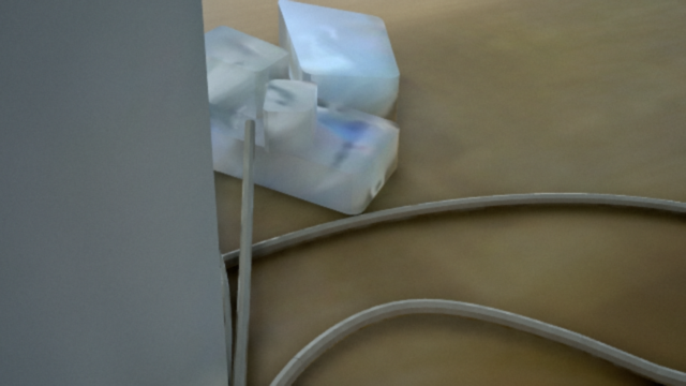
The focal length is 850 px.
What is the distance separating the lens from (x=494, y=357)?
1.293 ft

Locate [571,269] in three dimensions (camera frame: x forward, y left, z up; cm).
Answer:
(45.1, -12.2, -4.1)

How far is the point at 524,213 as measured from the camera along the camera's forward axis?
0.493 meters

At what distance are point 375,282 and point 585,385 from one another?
116 millimetres

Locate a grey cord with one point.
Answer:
(647,369)

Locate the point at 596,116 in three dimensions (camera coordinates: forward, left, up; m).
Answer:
(0.597, -0.179, 0.054)

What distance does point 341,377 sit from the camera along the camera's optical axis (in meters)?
0.381

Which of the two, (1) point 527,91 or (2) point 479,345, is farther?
(1) point 527,91

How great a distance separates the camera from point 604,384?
0.382 m

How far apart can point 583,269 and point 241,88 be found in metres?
0.227

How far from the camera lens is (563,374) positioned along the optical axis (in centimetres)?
38.6

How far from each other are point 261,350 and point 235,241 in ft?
0.282

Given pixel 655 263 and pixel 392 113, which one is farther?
pixel 392 113

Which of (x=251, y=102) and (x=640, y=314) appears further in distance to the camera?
(x=251, y=102)

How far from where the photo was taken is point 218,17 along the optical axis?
2.396 feet

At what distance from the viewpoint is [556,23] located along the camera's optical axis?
2.429 ft

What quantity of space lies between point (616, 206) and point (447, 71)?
0.202 m

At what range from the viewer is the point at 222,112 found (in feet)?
1.733
